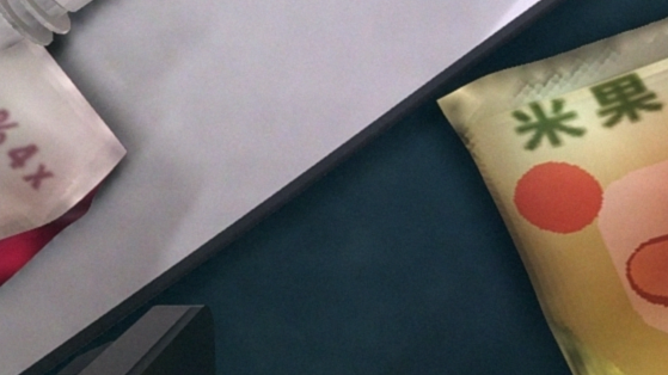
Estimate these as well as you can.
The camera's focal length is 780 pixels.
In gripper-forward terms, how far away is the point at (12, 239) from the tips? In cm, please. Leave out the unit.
6.0
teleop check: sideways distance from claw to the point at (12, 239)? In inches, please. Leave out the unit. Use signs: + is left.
4.2
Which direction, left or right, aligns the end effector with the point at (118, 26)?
left
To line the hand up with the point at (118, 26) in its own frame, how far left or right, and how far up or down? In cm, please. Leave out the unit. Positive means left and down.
[8.5, -4.9]
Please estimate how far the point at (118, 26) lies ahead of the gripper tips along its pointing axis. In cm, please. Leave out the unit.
6.7
